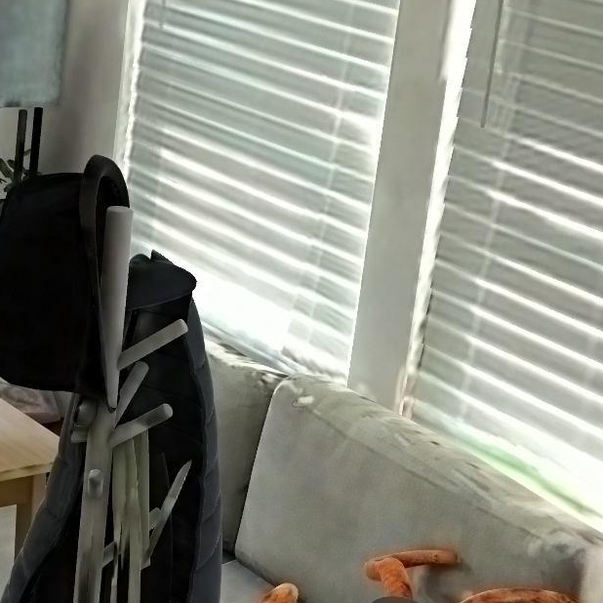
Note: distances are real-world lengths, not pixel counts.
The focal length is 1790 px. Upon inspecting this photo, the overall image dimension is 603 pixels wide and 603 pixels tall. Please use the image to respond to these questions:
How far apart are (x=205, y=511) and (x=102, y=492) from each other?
132mm

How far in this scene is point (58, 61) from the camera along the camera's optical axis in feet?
14.44

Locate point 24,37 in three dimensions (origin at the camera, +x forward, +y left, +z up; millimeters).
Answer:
(4321, 673, 642)

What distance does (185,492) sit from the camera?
2308 millimetres

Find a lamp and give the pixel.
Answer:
(10, 20)

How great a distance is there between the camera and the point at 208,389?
202.3 cm

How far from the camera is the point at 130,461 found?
197.8cm

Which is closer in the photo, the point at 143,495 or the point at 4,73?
the point at 143,495

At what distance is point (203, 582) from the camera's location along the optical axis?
2101 millimetres

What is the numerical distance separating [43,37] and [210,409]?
98.65 inches

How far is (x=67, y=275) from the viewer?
187.5 centimetres

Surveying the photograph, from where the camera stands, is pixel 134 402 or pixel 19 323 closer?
pixel 19 323

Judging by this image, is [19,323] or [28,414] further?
[28,414]

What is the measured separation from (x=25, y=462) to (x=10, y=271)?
0.77m

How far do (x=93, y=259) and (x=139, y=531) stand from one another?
0.33 meters

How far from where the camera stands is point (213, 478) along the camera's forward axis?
2.06m

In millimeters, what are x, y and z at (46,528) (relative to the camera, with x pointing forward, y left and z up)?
(2071, 294, -261)

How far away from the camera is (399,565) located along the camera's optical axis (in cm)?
300.4
